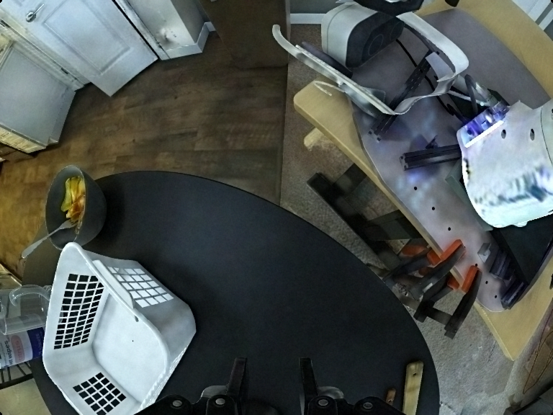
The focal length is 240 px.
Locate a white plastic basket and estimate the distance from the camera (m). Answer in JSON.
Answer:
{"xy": [124, 360], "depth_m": 0.288}

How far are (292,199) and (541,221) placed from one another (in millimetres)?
928

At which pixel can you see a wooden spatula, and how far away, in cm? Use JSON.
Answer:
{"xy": [410, 401], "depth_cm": 22.4}

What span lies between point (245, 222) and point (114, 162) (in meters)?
1.393

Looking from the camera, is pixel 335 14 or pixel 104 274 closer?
pixel 104 274

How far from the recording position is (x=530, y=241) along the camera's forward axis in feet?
0.719

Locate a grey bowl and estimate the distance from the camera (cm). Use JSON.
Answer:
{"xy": [93, 210], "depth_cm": 28.0}

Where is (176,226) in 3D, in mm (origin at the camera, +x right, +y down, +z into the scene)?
(-140, 27, 311)

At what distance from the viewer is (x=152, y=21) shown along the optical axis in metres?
0.954

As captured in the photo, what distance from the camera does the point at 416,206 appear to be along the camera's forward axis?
0.287 metres

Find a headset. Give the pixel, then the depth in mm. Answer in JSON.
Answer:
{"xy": [370, 31], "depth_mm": 243}

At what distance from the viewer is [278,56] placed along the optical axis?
1.091 m

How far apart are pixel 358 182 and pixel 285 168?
0.343 meters

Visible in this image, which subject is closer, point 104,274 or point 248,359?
point 104,274

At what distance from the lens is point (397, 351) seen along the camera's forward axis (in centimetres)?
24.9

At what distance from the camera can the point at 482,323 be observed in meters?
0.835

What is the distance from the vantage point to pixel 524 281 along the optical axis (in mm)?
217

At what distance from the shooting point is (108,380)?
28.7 centimetres

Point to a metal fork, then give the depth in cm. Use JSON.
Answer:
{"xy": [24, 255], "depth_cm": 22.1}

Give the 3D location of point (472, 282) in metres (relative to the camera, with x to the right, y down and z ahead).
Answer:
(0.281, 0.108, 0.246)

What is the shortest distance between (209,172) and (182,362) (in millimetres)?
963

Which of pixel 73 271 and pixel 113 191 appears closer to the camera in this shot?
pixel 73 271
